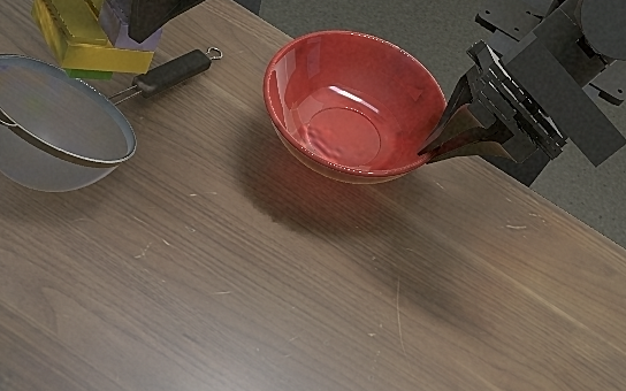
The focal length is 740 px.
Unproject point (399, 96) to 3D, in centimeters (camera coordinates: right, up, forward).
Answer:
(8.1, 9.2, 68.8)

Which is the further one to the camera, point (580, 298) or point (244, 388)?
point (580, 298)

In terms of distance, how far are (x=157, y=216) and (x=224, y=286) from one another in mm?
86

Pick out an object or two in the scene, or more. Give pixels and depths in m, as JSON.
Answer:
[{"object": "strainer", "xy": [51, 132], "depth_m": 0.647}, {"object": "pale lavender block", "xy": [111, 16], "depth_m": 0.524}, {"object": "red bowl", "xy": [342, 98], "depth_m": 0.696}, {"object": "yellow block", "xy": [84, 55], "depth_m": 0.516}]

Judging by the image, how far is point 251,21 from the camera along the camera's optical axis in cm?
78.7

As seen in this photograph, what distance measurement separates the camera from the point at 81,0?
544 millimetres

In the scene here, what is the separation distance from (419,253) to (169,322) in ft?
0.754

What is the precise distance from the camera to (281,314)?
604 millimetres

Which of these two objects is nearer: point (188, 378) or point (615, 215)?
point (188, 378)

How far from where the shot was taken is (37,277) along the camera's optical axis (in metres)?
0.580

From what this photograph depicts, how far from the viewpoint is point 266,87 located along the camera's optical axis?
0.616 m

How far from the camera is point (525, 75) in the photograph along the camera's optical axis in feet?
1.489

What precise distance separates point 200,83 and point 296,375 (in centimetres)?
30.5

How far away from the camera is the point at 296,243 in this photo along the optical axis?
64.5 centimetres

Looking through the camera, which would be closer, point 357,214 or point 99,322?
point 99,322

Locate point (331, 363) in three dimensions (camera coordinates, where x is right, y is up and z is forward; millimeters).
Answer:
(15, -135, 588)

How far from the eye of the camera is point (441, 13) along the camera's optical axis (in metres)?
2.238

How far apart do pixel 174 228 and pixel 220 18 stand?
26.0cm
